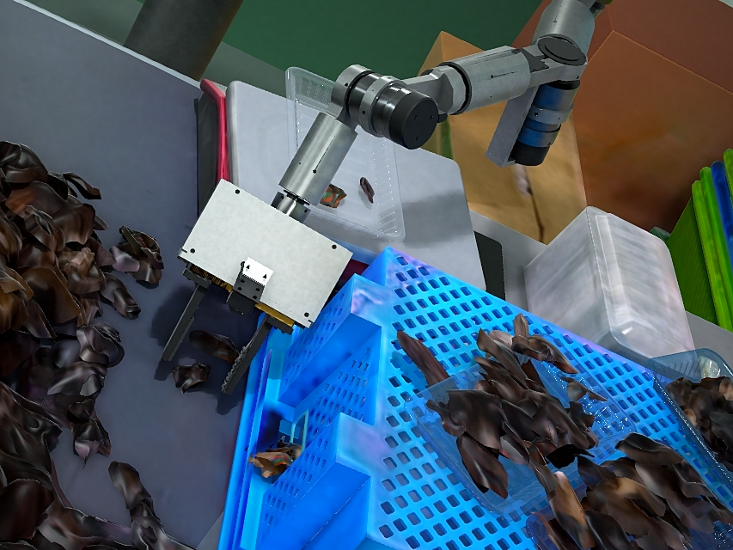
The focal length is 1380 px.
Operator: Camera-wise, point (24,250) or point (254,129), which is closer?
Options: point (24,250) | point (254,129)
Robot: point (24,250)
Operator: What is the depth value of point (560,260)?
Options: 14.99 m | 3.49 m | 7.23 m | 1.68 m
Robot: 1.68 m
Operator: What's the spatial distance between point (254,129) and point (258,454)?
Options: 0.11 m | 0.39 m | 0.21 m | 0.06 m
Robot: 0.39 m
